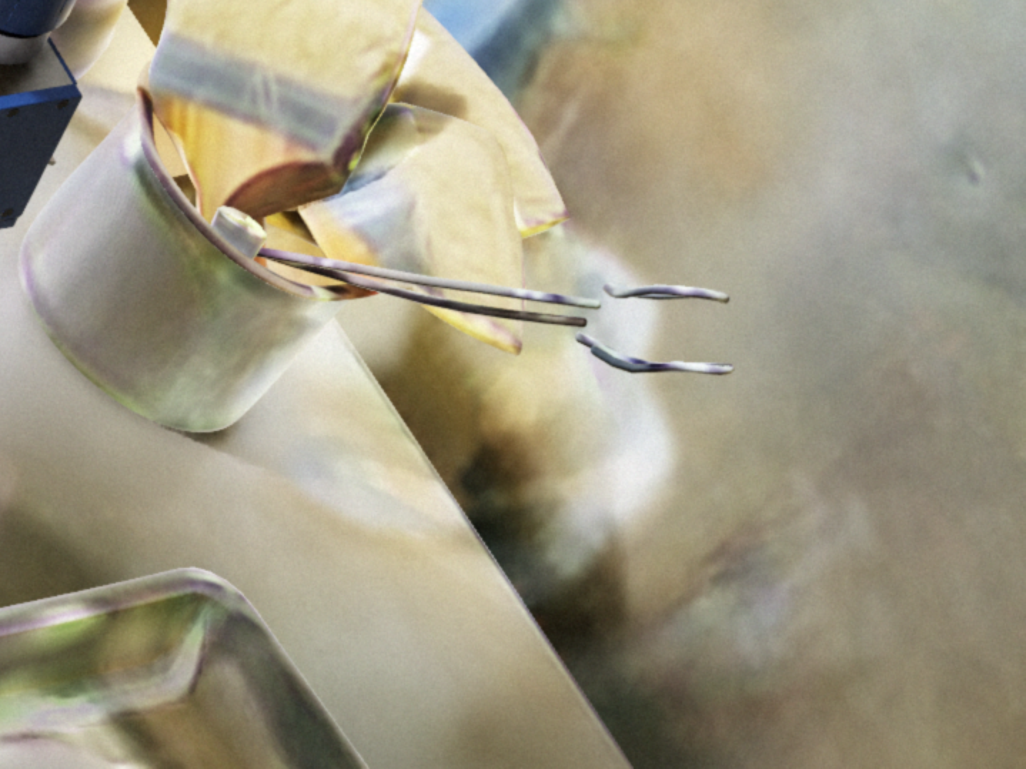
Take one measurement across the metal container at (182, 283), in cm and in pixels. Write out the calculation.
Physical size ~ 13.2 cm
Opposite edges: (73, 171), (276, 380)
Size in the image = sqrt((276 - 73)**2 + (380 - 171)**2) = 291 px
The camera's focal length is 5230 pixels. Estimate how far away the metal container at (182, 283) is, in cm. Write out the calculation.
Distance from the camera = focal length * physical size / size in the image = 5230 * 13.2 / 291 = 237.2 cm
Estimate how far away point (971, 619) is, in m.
2.35
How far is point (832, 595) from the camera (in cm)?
239.3
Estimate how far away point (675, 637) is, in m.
2.45
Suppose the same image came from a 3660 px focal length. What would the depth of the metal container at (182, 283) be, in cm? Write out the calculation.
Distance from the camera = focal length * physical size / size in the image = 3660 * 13.2 / 291 = 166.0 cm
